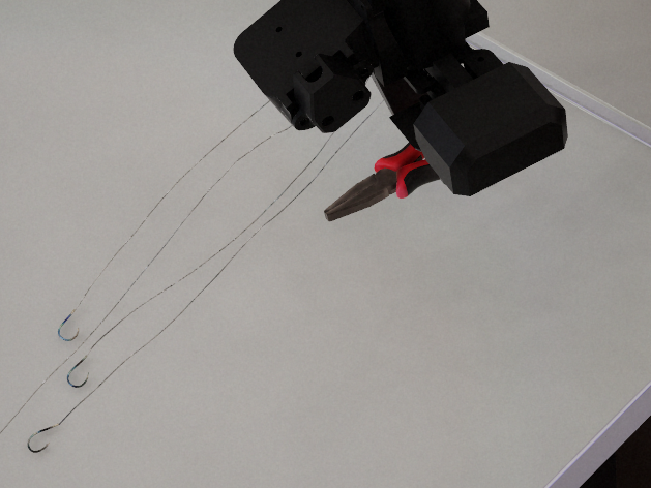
how far away is the spot at column 613, row 99 from the camera in this shot
I need it in m.
Answer: 1.29 m
how far away is the spot at column 308, row 291 from the camera in this shot
I need it in m.
Answer: 1.23 m
how far away is the spot at column 158, row 181 from the camera in this shot
I need it in m.
Answer: 1.30 m
how far away is the spot at column 280, row 44 from the camera in this shot
I need it in m.
Answer: 1.11 m
how far away is the spot at column 648, row 360 from the camera in this shot
I need it in m.
Answer: 1.18 m
how far away is the spot at column 244, row 335 from the camera in this shot
I need it in m.
Answer: 1.22 m
What depth would a depth sensor at the camera report for the spot at column 191, row 75? I need it in m.
Answer: 1.35 m
